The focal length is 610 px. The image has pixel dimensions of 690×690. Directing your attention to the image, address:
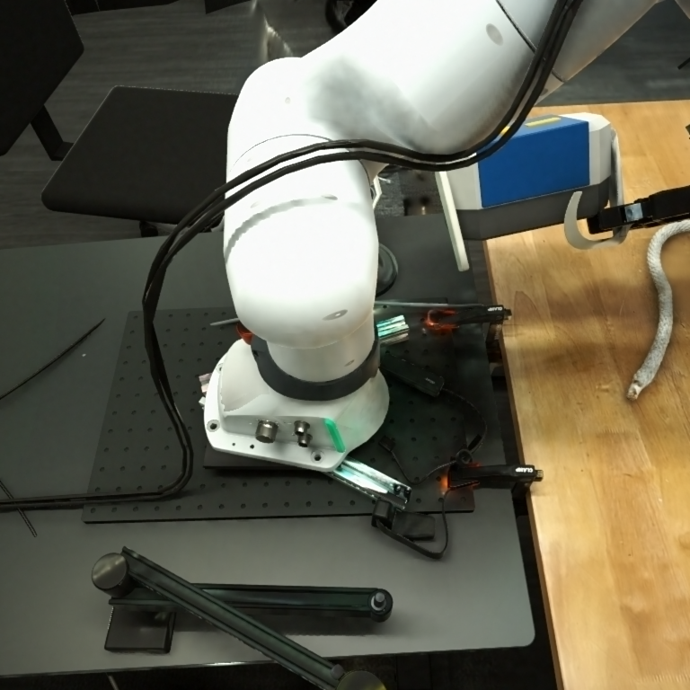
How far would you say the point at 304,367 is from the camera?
574mm

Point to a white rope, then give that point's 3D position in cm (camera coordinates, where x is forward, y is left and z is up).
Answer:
(659, 348), at (79.2, -41.2, -0.4)

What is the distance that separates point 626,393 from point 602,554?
0.208 meters

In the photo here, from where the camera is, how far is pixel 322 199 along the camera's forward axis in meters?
0.387

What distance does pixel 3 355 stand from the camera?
85.5 centimetres

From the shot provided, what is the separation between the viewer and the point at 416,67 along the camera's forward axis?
34.0cm

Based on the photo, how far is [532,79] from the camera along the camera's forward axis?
1.049 ft

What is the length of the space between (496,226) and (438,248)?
0.860ft

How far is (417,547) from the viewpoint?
2.132 ft

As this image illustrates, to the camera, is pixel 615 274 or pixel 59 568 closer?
pixel 59 568

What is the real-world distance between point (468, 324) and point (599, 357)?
178 millimetres

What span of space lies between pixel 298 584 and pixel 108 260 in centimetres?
58.0

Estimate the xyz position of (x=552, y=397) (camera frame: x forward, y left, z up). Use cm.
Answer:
(78.0, -26.8, -6.8)

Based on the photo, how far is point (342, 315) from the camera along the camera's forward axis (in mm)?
390

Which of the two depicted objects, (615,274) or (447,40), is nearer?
(447,40)

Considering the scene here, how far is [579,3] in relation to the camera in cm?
29.9

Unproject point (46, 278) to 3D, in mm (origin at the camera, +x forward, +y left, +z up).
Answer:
(931, 460, 103)

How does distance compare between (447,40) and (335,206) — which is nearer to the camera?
(447,40)

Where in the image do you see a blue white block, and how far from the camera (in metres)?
[529, 196], 0.643 metres
